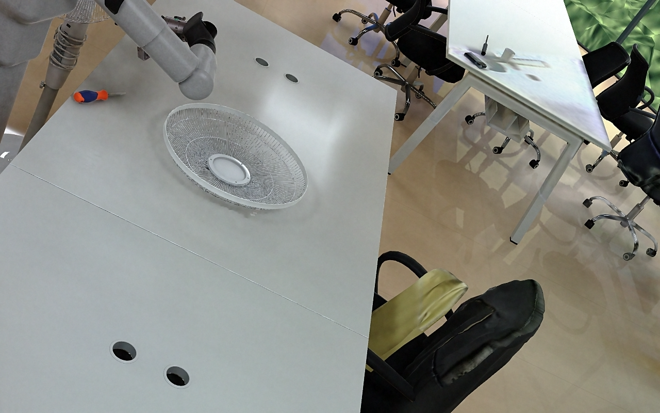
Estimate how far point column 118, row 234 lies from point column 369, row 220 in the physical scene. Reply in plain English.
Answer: About 0.88 meters, straight-line.
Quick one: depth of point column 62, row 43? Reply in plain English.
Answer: Roughly 2.87 meters.
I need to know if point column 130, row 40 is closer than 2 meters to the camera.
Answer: no
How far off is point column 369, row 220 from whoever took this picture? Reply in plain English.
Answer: 2.66 meters.
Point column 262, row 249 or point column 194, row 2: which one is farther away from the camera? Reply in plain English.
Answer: It would be point column 194, row 2.
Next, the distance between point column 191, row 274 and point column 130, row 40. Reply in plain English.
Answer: It's about 1.06 meters.
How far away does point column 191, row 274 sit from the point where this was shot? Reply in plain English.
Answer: Roughly 2.06 meters.
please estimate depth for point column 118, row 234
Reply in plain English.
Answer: Maybe 2.04 meters.
